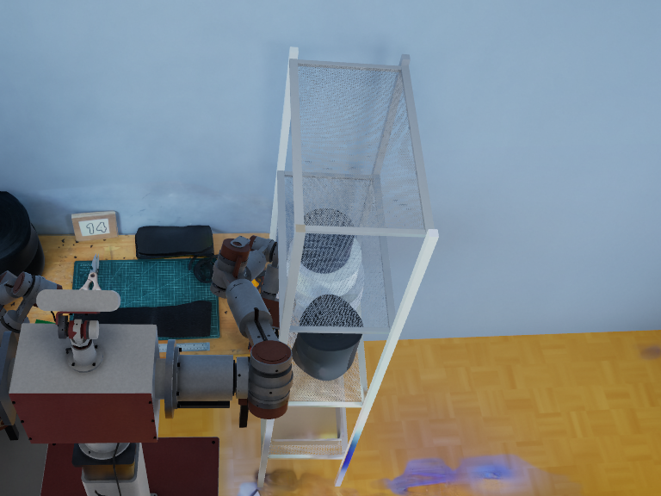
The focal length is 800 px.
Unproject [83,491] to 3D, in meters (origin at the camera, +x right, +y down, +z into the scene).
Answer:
(-0.816, 0.802, 2.625)

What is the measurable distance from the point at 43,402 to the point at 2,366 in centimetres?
11.7

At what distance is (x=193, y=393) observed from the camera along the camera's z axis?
68.67 inches

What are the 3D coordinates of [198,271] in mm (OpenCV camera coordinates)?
(-424, 76, 2553)

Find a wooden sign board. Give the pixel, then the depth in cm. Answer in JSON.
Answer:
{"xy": [99, 224], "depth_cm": 255.9}

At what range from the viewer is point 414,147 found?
193.3cm

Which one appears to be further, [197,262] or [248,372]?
[197,262]

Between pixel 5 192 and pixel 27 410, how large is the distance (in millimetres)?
960

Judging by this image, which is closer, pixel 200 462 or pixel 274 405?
pixel 274 405

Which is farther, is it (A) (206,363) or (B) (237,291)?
(B) (237,291)

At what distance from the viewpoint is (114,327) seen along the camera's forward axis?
1.726 metres

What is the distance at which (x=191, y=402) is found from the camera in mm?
1804

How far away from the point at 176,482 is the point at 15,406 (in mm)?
1136

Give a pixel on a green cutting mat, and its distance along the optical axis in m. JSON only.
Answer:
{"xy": [168, 289], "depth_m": 2.541}

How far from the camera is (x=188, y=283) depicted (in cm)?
256.4

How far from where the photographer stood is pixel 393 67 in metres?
2.094

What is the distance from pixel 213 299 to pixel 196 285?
0.076 meters

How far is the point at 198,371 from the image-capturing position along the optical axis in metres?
1.743

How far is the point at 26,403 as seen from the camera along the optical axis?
1645mm

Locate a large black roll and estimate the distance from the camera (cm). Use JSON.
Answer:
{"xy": [35, 265], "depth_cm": 243.9}
